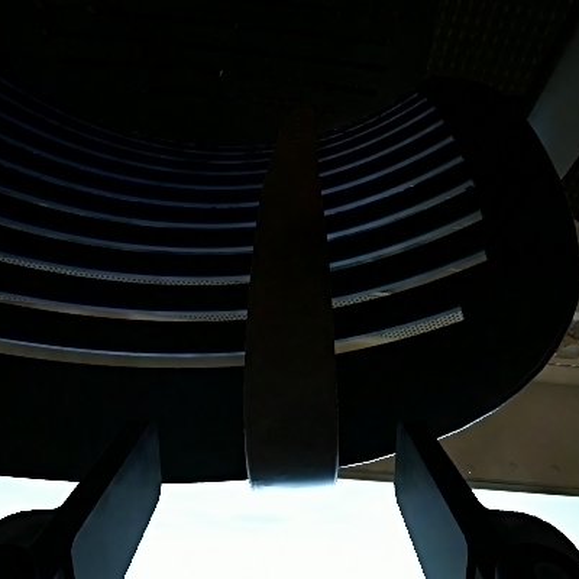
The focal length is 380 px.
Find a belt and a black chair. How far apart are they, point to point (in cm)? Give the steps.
Belt: at (296, 413), depth ≈ 14.8 cm
Black chair: at (74, 112), depth ≈ 34.9 cm
Gap in the image plane ≈ 29.2 cm
Depth gap = 34.9 − 14.8 = 20.1 cm
Total distance = √(gap in the image plane² + depth gap²) = √(29.2² + 20.1²) = 35.4 cm
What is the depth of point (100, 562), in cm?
6.5
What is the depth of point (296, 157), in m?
0.288
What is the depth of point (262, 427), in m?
0.148
